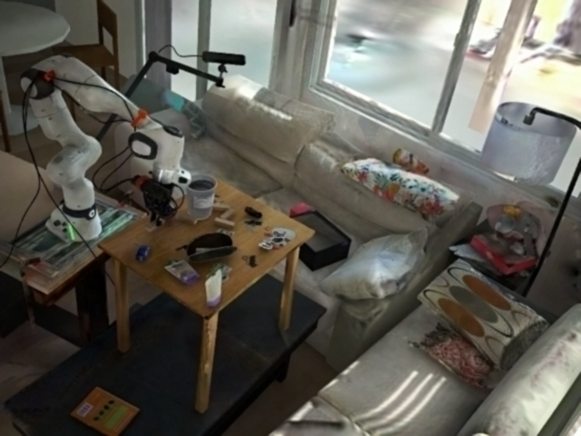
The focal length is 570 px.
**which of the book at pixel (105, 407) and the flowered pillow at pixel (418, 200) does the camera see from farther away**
flowered pillow

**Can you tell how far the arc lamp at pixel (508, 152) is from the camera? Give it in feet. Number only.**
8.3

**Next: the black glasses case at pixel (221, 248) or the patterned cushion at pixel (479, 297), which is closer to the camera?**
black glasses case

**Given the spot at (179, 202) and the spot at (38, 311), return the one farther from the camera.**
spot at (38, 311)

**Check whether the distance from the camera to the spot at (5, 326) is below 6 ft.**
No.

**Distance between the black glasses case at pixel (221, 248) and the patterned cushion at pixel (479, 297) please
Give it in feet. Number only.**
4.0

